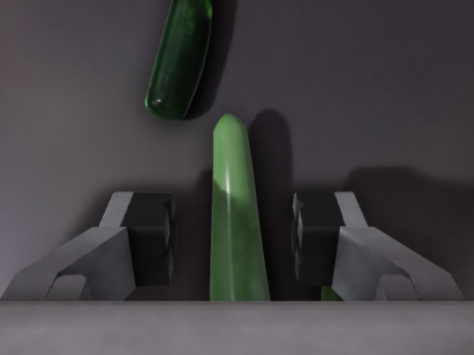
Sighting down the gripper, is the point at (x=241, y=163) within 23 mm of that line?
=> Yes
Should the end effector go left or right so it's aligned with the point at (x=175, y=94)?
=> left
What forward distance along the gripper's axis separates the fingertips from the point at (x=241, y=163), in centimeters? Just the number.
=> 0.8
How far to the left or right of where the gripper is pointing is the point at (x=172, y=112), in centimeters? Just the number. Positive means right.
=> -1.8
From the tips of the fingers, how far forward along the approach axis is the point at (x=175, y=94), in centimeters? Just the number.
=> 2.5
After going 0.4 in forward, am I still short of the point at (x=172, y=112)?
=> Yes
